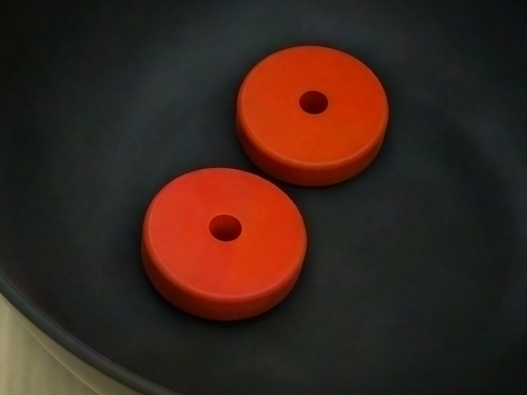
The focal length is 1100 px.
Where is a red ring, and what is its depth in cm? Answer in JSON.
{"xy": [209, 286], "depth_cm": 23.6}
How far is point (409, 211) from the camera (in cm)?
26.2
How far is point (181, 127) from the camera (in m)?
0.278
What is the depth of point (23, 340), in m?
0.248
